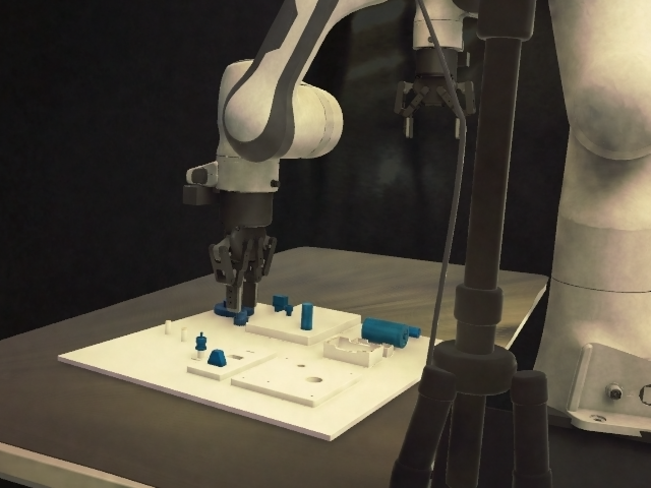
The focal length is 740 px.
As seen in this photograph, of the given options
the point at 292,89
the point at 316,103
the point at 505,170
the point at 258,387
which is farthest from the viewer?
the point at 316,103

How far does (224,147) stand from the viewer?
1014mm

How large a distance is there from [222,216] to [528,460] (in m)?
0.632

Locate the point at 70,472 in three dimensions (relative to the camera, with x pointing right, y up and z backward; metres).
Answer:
(-0.217, -0.195, -0.635)

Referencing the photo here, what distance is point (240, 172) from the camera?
3.297 feet

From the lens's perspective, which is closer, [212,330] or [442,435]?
[442,435]

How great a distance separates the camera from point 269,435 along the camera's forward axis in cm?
72.1

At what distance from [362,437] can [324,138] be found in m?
0.404

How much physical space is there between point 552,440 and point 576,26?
438 millimetres

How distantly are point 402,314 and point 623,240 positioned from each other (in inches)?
19.56

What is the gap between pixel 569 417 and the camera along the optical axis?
0.786 metres

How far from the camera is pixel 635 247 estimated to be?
774 mm

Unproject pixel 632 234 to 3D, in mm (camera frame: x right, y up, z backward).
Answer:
(318, 10, -771)

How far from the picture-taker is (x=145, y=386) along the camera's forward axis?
833mm

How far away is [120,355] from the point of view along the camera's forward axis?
91.5 centimetres

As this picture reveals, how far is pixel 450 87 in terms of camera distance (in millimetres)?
498

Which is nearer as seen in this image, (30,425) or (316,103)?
(30,425)
